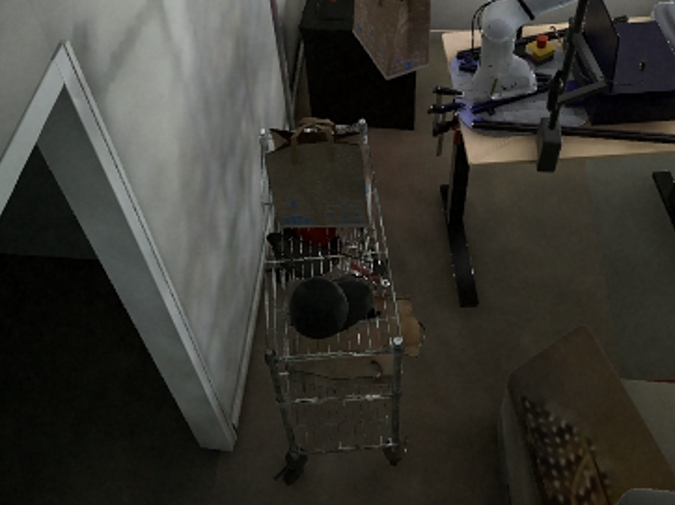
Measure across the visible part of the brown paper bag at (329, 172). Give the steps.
Real size ≈ 31.1 cm
Opposite edges: (268, 172), (369, 172)
Size in the image = 369 - 268 = 101 px
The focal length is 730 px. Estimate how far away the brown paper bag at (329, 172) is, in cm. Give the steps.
Depth = focal length × real size / size in the image = 730 × 31.1 / 101 = 224.8 cm
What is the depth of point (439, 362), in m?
3.10
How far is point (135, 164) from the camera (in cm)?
183.4
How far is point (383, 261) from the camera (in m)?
3.46
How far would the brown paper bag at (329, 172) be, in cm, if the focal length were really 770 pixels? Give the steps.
Depth = focal length × real size / size in the image = 770 × 31.1 / 101 = 237.1 cm
